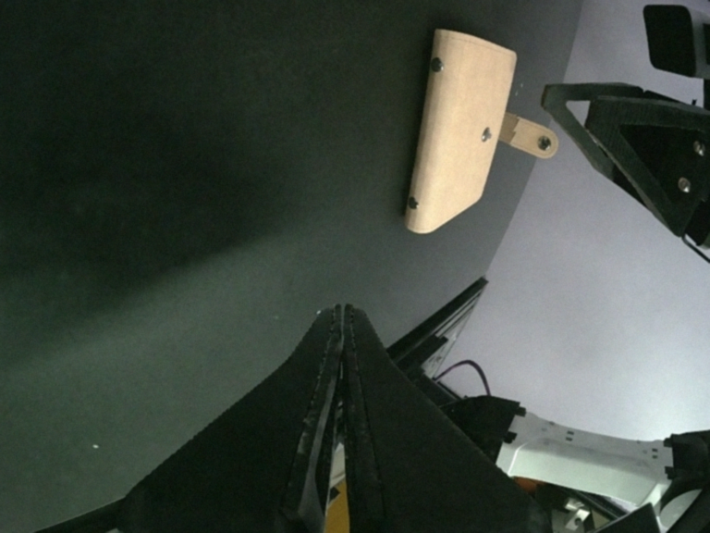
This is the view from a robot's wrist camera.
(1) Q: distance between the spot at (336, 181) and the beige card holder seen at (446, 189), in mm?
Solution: ~65 mm
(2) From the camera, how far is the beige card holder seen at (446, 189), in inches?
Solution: ~6.1 in
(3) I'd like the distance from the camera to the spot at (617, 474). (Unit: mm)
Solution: ~174 mm
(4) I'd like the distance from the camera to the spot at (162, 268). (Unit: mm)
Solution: ~82 mm
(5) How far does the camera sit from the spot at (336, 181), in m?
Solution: ~0.122 m
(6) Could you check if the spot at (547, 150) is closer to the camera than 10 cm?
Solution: No
